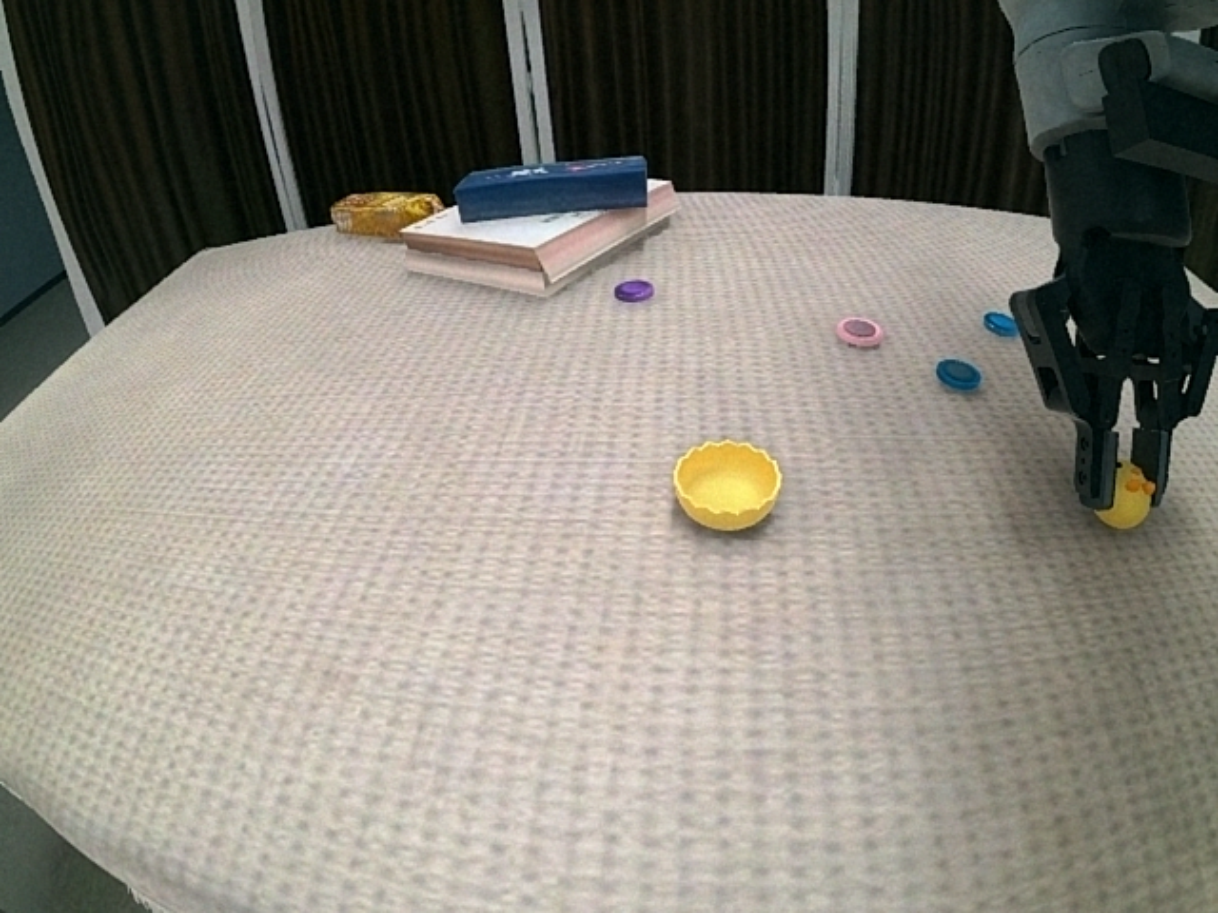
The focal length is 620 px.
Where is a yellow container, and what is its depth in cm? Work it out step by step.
Location: (735, 493)
Opposite edges: (673, 485), (779, 485)
Apparent span = 779 − 673 = 106 px
Physical span ≈ 4.7 cm
Depth = focal length × physical span ÷ apparent span = 620 × 4.7 ÷ 106 = 27.5 cm
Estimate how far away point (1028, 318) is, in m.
0.225
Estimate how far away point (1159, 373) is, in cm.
20.9
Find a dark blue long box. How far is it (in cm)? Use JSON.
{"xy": [484, 198], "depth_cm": 49.1}
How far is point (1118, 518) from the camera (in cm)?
22.2
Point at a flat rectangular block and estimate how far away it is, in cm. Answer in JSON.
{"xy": [550, 255], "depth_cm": 45.0}
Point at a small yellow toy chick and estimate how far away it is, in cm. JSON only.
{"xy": [1137, 508], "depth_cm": 21.5}
